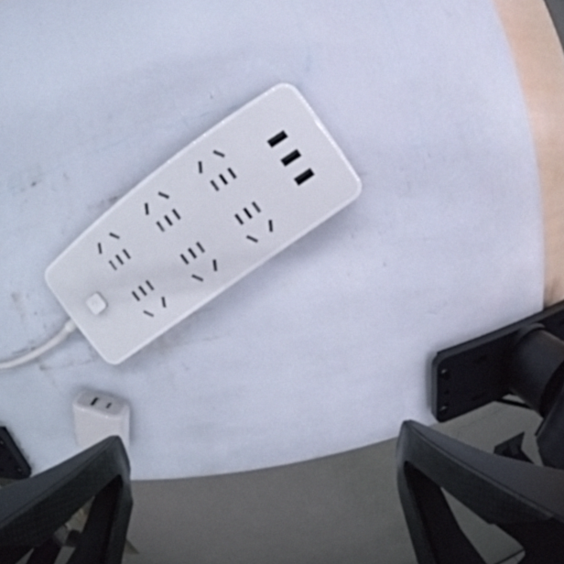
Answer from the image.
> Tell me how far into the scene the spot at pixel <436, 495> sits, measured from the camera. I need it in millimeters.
75
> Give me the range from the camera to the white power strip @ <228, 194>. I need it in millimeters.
197
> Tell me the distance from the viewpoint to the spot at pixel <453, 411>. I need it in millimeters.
265
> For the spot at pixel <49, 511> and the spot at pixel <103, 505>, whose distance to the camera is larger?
spot at pixel <103, 505>
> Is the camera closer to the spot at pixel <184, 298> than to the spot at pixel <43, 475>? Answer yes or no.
No.
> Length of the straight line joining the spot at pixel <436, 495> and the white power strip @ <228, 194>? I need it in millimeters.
181
